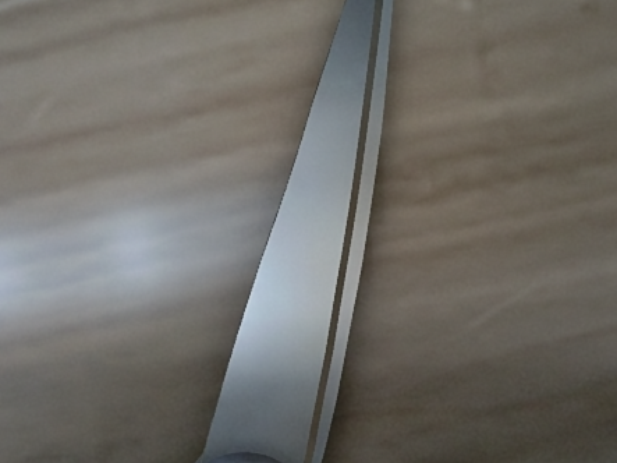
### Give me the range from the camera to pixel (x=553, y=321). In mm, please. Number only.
104

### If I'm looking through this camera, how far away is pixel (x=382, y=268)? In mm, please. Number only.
99

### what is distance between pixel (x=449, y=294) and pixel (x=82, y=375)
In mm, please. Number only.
63

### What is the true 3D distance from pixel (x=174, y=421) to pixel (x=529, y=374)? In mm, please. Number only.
62

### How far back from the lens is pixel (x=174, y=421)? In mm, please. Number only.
100

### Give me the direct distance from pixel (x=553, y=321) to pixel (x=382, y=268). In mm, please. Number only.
31

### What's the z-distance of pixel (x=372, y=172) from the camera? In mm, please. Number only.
89

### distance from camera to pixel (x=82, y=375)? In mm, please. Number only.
96

